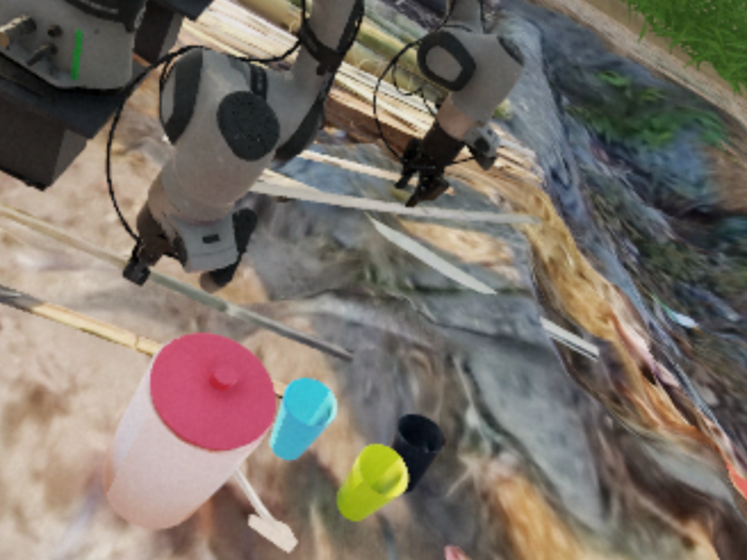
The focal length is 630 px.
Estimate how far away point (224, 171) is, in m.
0.61
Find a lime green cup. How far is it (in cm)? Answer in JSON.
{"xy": [374, 481], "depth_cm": 85.2}
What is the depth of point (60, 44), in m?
0.87
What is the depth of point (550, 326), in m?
1.20
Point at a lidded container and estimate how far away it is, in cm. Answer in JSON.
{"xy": [171, 476], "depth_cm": 62.3}
